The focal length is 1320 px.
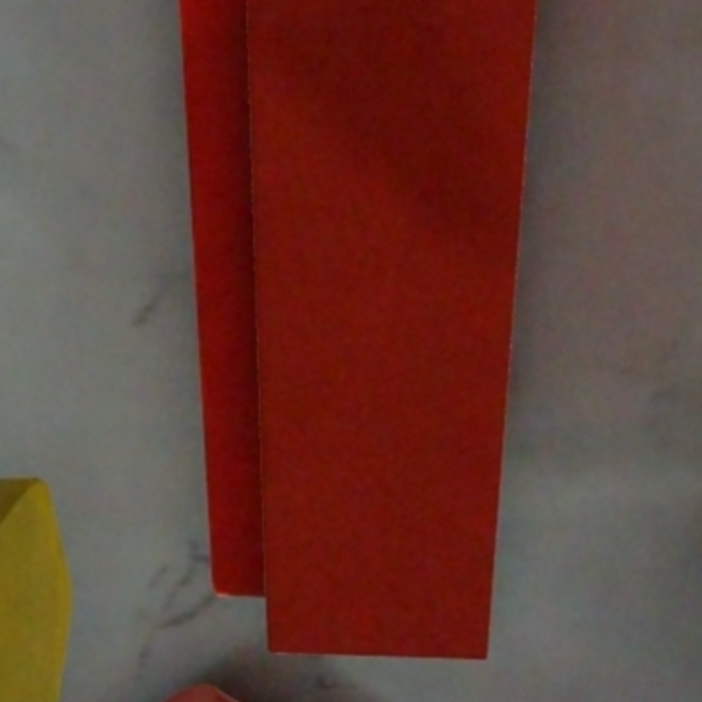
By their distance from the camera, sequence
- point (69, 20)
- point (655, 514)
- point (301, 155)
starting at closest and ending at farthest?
point (301, 155) < point (69, 20) < point (655, 514)

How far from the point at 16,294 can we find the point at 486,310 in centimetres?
5.7

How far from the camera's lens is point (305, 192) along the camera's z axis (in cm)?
9.3

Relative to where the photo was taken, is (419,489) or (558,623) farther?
(558,623)

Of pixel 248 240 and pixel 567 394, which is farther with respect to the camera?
pixel 567 394

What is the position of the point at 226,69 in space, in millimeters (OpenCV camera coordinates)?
(-9, -19, 91)

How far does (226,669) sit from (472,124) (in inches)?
3.54

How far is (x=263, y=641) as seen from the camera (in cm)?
15.6

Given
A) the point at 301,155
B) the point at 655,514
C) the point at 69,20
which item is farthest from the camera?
the point at 655,514

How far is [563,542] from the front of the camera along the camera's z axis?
14.7 cm

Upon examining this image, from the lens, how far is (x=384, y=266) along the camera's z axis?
9.5 cm

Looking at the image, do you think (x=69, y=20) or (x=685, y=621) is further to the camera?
(x=685, y=621)

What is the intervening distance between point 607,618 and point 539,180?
55 mm

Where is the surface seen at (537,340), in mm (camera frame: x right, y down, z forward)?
(19, -1, 134)

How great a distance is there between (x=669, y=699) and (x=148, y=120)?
0.300 ft

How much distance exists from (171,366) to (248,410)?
0.112 ft

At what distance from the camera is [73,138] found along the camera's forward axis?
125 millimetres

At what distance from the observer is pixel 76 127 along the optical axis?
12.5cm

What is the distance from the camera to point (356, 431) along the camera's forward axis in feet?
0.337

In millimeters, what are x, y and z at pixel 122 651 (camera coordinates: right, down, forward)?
(-27, 36, 158)

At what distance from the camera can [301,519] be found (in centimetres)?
10.7

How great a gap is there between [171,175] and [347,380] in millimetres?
37

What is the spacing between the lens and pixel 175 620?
0.508ft
